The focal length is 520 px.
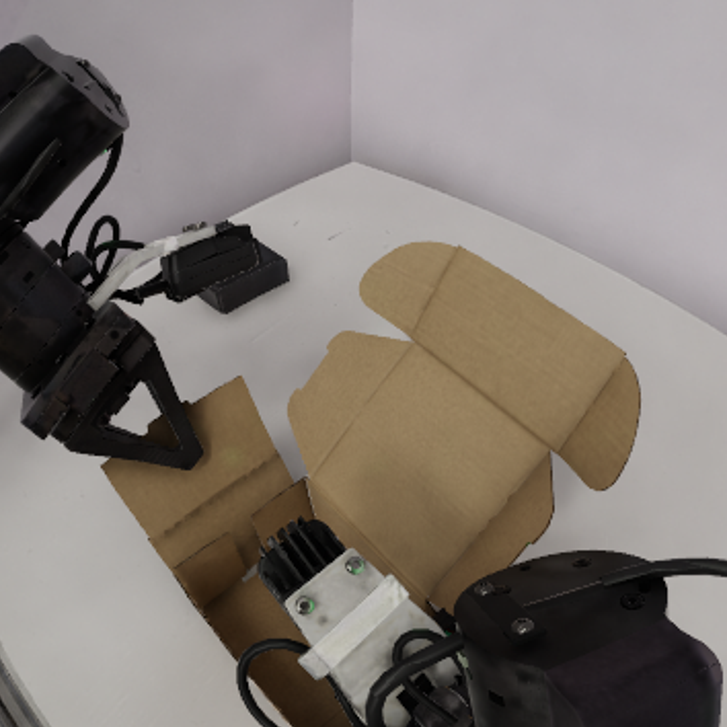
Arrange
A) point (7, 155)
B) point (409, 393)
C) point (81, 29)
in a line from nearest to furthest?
1. point (7, 155)
2. point (409, 393)
3. point (81, 29)

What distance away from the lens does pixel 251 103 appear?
24.31 inches

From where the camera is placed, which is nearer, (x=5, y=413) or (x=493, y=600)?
(x=493, y=600)

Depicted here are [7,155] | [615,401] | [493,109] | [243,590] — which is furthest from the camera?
[493,109]

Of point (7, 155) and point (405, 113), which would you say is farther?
point (405, 113)

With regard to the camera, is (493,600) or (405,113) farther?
(405,113)

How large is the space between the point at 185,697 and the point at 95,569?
120 mm

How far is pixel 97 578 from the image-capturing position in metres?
0.32

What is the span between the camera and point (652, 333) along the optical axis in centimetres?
48.6

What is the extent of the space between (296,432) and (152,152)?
0.43 meters

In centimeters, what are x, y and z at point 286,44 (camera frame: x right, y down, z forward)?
(-11.4, -42.9, 60.1)

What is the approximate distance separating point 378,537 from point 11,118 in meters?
0.27

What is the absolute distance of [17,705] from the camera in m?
0.26

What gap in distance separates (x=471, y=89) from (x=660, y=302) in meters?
0.35

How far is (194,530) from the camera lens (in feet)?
0.97

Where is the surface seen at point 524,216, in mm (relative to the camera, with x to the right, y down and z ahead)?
(206, -203, 651)

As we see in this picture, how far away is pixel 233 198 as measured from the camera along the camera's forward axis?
2.222 feet

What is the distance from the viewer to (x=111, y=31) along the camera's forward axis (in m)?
0.43

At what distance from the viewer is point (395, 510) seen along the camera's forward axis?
26.5 centimetres

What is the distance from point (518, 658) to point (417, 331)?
21.1 cm

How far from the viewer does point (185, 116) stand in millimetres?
556

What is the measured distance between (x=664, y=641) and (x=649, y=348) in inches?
17.77

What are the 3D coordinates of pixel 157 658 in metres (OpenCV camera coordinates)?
(-0.140, 0.178, 0.275)
